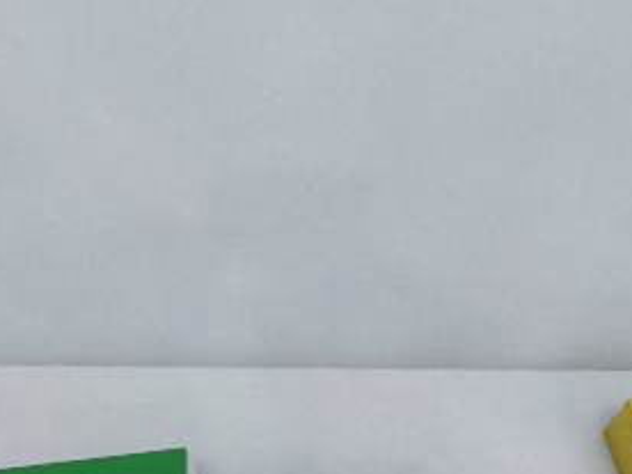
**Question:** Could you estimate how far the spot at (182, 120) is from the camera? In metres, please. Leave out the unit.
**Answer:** 0.37

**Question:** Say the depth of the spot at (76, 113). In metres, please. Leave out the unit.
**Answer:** 0.36

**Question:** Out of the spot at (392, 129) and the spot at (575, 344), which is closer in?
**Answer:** spot at (392, 129)

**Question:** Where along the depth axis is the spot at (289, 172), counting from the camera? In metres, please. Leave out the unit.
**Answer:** 0.39

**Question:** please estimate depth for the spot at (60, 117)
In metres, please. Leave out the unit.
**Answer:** 0.37

